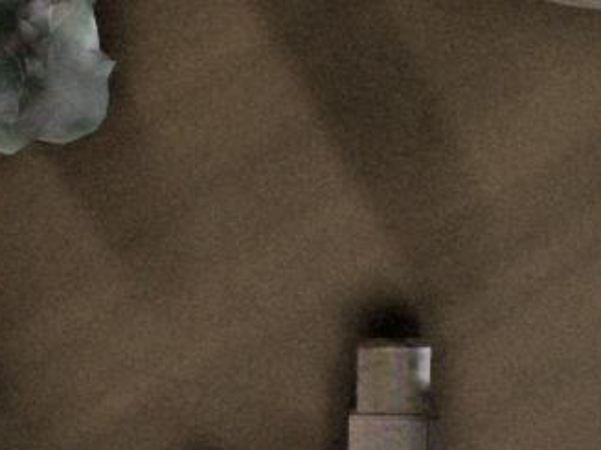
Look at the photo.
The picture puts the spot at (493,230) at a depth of fourteen centimetres.
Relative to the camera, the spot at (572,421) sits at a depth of fifteen centimetres.
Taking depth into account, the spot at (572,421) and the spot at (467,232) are four centimetres apart.
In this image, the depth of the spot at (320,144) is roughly fourteen centimetres.
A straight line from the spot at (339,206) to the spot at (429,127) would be two centimetres long.
